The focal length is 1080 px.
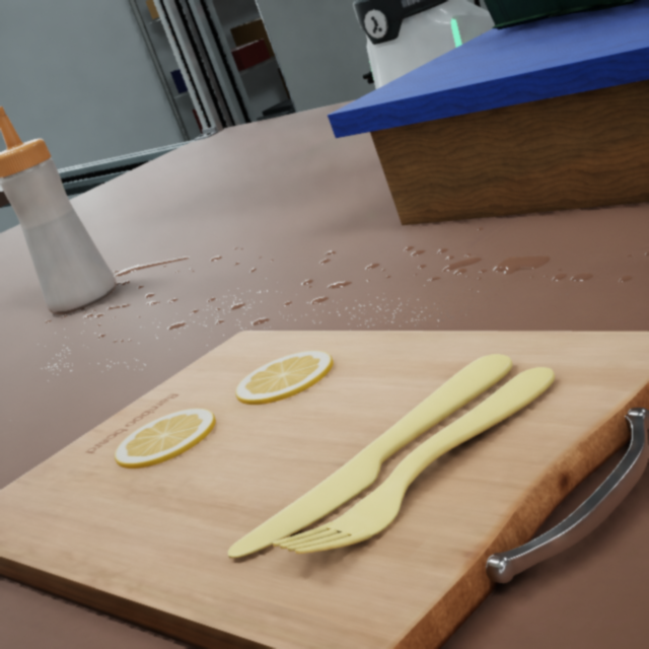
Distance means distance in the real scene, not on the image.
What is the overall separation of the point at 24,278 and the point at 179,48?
75.6 cm

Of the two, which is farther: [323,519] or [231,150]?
[231,150]

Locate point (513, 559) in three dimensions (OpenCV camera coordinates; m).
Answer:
(0.067, 0.083, 0.384)

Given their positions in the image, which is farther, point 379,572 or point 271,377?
point 271,377

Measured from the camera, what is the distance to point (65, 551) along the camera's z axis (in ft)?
1.663

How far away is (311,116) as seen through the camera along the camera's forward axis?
1.699m

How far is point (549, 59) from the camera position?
2.436 feet

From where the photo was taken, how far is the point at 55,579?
0.491 meters

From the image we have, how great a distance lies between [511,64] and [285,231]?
0.319 meters

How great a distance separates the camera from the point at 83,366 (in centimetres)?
84.4

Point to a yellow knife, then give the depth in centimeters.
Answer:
(352, 485), 45.9 centimeters

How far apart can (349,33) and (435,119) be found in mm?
1746

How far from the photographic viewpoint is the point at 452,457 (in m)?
0.458

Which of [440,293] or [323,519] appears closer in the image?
[323,519]

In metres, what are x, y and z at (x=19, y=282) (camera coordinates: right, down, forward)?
(-0.357, -0.049, 1.264)

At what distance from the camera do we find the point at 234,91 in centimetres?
191.9

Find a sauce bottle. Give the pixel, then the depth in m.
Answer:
(43, 214), 1.000 m

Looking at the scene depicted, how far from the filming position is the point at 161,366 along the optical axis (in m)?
0.774

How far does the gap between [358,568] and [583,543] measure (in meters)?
0.084

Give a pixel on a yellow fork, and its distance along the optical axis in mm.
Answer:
(345, 528), 425 mm
